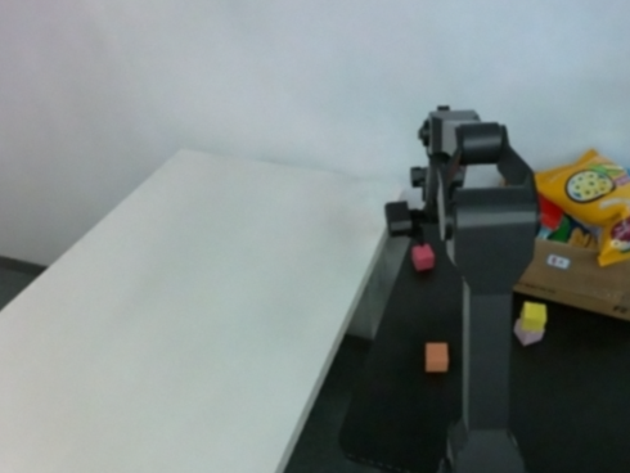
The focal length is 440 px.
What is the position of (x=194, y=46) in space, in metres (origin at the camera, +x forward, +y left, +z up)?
(1.013, 0.239, 0.390)

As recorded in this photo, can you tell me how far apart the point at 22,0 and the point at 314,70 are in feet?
2.210

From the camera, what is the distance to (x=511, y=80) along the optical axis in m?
0.775

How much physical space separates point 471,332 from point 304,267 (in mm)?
502

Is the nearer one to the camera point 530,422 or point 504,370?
point 504,370

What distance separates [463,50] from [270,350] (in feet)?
2.014

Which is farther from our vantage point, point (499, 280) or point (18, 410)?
point (18, 410)

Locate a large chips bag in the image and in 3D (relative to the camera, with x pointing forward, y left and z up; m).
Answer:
(611,202), at (0.644, -0.469, 0.055)

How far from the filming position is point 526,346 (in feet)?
2.381

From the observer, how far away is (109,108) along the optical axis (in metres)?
1.245

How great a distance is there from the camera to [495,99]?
80.9 cm

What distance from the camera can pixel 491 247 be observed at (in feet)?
1.169

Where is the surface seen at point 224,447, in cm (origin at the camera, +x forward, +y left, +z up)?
(62.1, 12.2, -29.4)

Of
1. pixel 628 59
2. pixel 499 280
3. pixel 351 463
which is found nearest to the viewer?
pixel 499 280

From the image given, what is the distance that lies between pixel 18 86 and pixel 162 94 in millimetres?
449

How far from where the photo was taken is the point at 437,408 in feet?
2.210

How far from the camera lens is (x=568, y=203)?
696mm

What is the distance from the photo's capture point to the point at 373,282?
1129 millimetres
